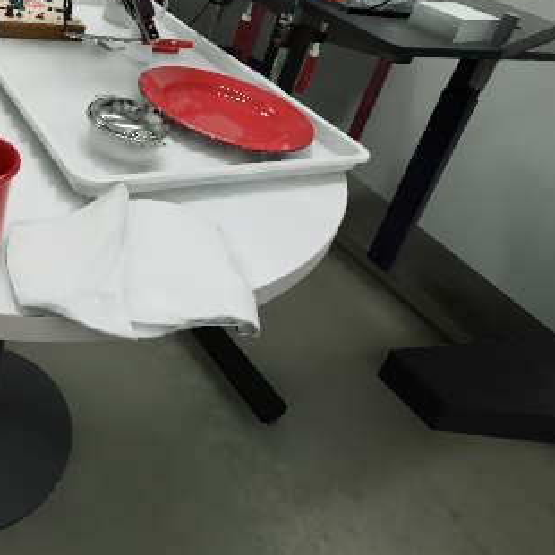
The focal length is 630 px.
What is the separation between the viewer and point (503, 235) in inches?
90.29

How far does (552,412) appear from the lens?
1.77m

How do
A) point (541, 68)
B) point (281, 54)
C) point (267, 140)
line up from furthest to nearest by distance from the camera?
point (541, 68) → point (281, 54) → point (267, 140)

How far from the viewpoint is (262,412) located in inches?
56.33

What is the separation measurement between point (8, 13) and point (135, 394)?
0.87 metres

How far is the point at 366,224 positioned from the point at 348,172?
15.37 inches

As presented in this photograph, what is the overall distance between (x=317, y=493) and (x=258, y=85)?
841 mm

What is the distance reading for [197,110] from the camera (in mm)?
860

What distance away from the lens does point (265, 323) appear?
5.799 ft

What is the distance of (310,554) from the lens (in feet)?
4.36

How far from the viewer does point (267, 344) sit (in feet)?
5.60

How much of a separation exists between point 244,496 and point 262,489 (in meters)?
0.04

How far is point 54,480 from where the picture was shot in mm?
1195

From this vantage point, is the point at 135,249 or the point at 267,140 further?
the point at 267,140

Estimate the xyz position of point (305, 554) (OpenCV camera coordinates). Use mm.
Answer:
(28, 470, 1323)

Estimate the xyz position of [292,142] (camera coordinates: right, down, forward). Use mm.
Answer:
(20, -182, 845)

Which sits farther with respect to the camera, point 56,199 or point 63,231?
point 56,199

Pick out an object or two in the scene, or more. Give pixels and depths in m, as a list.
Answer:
- red plate (249,122): 0.889 m
- white cloth (172,278): 0.552 m
